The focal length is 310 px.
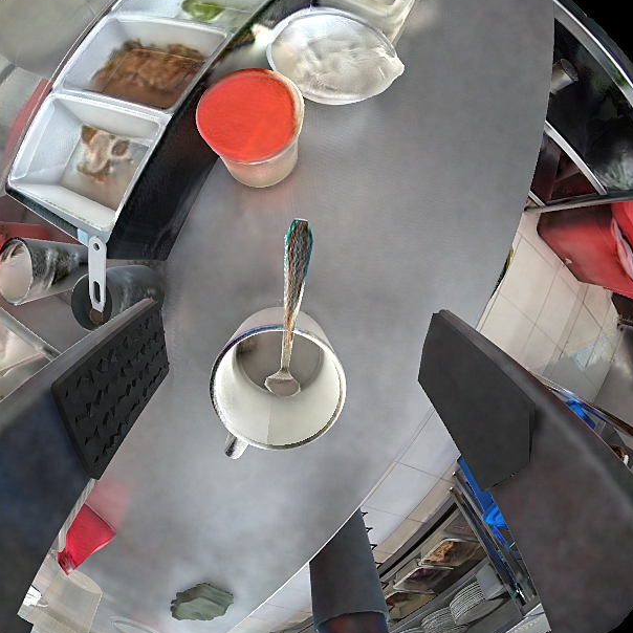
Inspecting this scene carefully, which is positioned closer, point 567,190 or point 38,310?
point 38,310

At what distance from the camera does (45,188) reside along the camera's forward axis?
17.4 cm

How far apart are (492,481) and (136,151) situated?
11.76 inches

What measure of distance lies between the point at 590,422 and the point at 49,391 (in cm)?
156.7

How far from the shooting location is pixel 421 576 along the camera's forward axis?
1219mm

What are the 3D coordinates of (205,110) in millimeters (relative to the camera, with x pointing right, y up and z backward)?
(-65, 132, -153)

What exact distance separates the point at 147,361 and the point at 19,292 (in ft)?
0.73

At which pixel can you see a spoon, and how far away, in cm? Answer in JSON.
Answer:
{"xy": [298, 246], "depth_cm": 12.5}

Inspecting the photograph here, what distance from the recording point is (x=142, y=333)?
7.1 cm

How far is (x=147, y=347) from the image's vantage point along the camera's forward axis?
7.4cm

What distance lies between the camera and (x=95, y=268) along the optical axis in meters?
0.17

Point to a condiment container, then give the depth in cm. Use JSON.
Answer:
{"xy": [92, 153], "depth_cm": 19.5}

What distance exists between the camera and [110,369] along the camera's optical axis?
2.21 inches

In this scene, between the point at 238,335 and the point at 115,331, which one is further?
the point at 238,335

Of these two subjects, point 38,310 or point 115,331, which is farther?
point 38,310

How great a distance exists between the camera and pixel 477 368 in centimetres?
6.4

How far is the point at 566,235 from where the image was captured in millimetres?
995

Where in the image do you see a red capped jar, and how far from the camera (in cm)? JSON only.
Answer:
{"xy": [253, 106], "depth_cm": 15.6}

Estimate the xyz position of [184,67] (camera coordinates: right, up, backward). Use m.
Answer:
(-0.103, 0.216, -0.183)

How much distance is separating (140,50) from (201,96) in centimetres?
14.3
